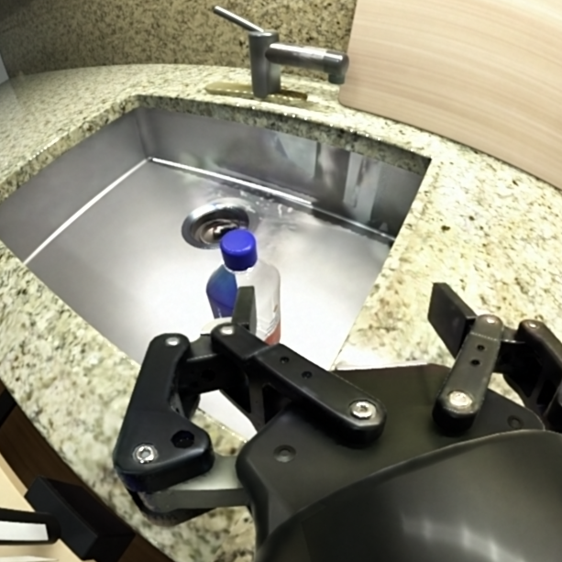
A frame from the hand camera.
Operator: Depth reading at the cutting board near (470, 34) in mm?
Robot: 319
Operator: Depth reading at point (541, 249) in mm?
Robot: 281
Operator: Depth reading at point (300, 106) in mm?
Robot: 465
Operator: Depth reading at point (303, 118) in mm?
Robot: 439
Operator: Depth reading at point (544, 151) in mm?
Robot: 341
